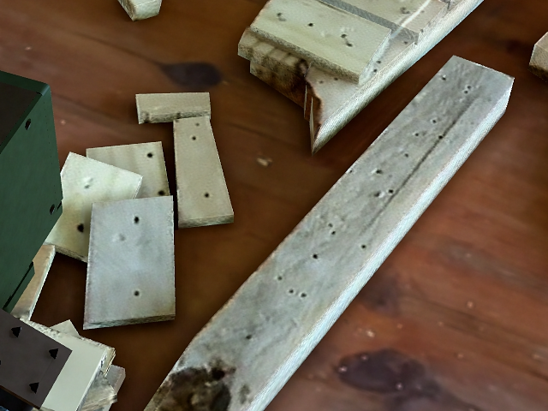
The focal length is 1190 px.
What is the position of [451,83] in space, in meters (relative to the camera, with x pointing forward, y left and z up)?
(0.746, -0.112, 0.077)

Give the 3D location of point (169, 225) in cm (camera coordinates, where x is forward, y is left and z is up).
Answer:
(66.2, 5.8, -1.1)

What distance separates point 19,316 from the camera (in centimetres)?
61.5

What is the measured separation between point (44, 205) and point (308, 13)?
346 millimetres

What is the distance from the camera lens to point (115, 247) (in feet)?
2.131

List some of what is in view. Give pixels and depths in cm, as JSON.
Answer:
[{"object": "block", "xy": [193, 192], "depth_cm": 69.1}, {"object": "grey thick batten", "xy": [229, 346], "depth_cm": 60.2}]

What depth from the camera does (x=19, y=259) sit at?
46.1cm

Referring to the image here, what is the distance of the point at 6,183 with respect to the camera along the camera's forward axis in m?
0.429

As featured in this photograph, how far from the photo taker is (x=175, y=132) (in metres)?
0.723

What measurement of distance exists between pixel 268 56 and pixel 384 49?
0.252 feet

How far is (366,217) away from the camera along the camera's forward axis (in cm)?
66.6

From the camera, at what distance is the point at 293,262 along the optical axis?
0.640 metres

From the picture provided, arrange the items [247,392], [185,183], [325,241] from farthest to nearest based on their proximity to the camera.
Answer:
[185,183]
[325,241]
[247,392]

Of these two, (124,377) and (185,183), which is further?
(185,183)

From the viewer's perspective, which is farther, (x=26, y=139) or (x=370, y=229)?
(x=370, y=229)

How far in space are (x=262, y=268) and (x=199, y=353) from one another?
2.52 inches

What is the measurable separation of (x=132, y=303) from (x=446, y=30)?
312 millimetres

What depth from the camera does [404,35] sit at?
2.537 ft
